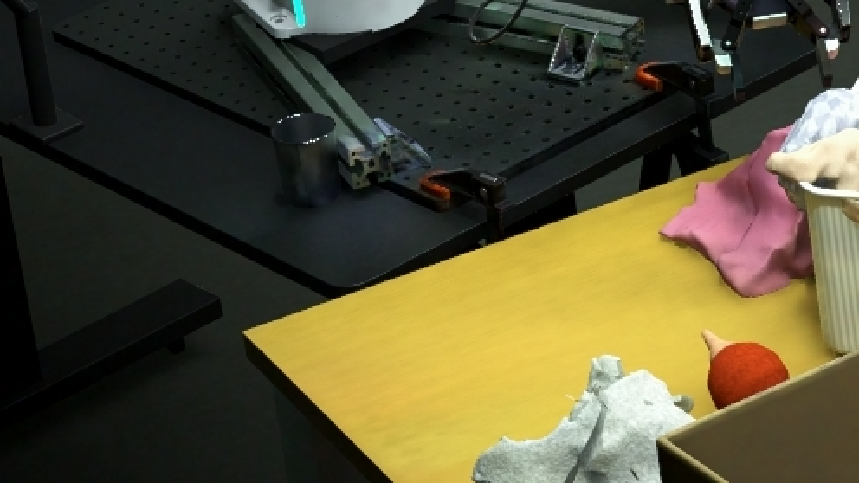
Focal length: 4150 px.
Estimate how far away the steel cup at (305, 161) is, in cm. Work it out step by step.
Physical size ≈ 8.9 cm
Endpoints: (301, 112), (310, 207)
Size in the image = √((310 − 301)² + (207 − 112)²) = 95 px
Distance = focal length × physical size ÷ size in the image = 4150 × 8.9 ÷ 95 = 388.8 cm
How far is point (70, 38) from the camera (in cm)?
409.6
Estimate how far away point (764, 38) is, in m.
3.978
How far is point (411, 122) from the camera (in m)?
3.863
